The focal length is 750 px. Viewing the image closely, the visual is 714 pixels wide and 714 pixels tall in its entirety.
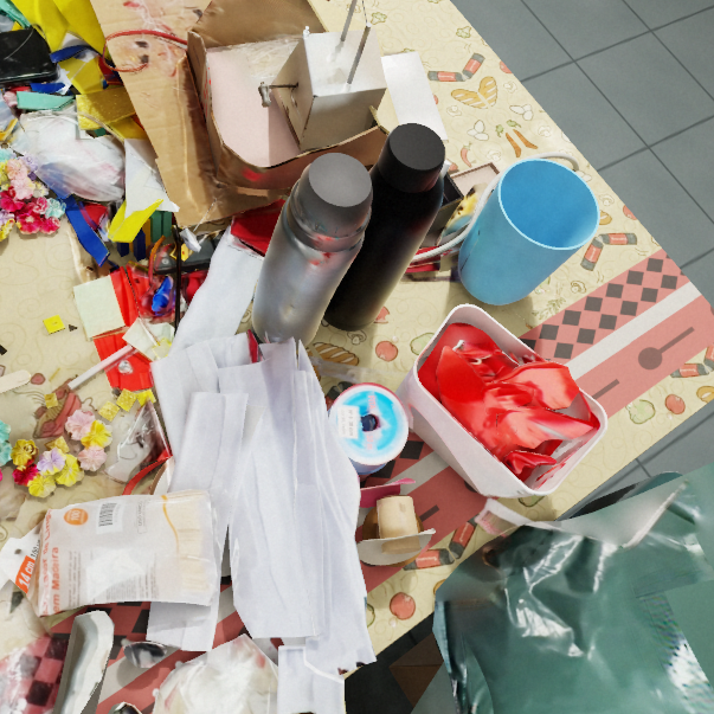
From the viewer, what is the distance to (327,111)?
70.9 centimetres

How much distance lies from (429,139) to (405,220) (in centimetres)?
6.6

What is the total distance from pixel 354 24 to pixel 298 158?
207mm

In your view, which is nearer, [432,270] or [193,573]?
[193,573]

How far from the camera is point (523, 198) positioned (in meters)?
0.787

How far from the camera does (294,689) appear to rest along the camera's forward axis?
60.7 cm

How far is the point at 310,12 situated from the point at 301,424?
44.8cm

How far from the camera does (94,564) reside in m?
0.601

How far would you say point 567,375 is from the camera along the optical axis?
0.686 metres

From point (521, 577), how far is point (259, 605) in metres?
0.237

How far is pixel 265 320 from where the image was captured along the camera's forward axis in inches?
27.73

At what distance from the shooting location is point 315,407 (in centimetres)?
65.4

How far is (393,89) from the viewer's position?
81.3cm

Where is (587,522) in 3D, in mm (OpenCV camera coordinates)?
(215, 154, 718)

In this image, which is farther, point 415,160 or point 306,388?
point 306,388

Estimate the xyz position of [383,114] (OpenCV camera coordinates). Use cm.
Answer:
(2.6, -24.5, 75.2)

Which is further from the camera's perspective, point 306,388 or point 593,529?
point 593,529
